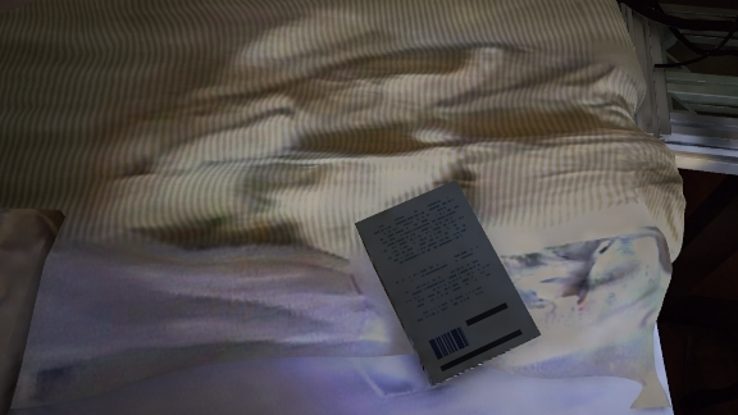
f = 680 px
What's the camera's distance to the spot at pixel (105, 388)? approx. 710 mm
Between the book near (465, 315) and the spot at pixel (733, 12), which is at greater depth? the spot at pixel (733, 12)
Of the two, the spot at pixel (417, 324) and the spot at pixel (264, 78), which one is farther back? the spot at pixel (264, 78)
Depth reading at the spot at pixel (360, 5)? approx. 901 mm
What's the camera's distance to the spot at pixel (131, 347)? approx. 720 mm
The spot at pixel (123, 144): less than 300 mm from camera? True or false? false
